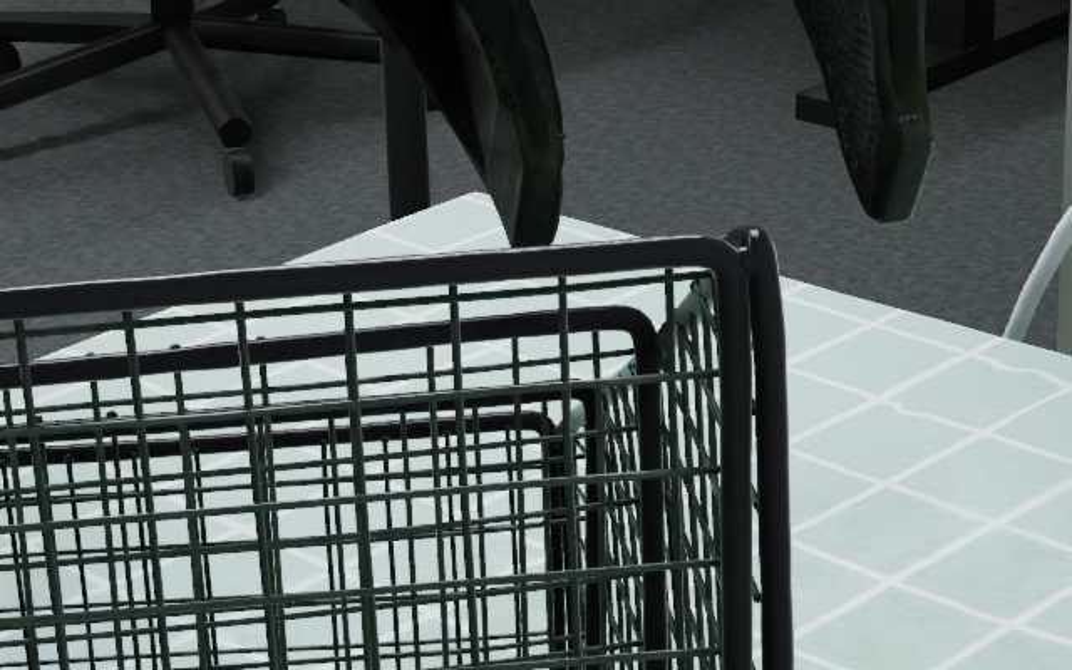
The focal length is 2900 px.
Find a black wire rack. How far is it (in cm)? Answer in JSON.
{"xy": [732, 262], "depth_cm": 34.3}
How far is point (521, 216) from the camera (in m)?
0.412
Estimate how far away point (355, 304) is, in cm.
34.2
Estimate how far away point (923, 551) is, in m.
0.796
